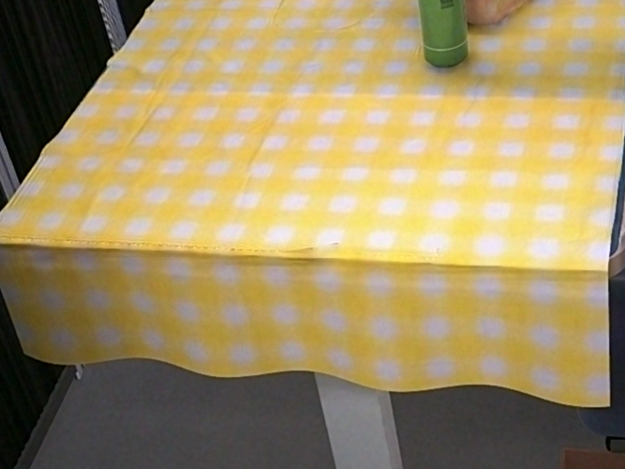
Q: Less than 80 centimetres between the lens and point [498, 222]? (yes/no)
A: No
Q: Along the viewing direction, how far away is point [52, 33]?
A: 216 centimetres
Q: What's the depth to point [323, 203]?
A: 133 centimetres
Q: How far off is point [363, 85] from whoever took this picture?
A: 150 centimetres
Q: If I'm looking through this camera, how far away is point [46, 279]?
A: 139 centimetres
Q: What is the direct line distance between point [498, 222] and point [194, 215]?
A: 34 centimetres
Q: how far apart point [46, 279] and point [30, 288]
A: 3 centimetres
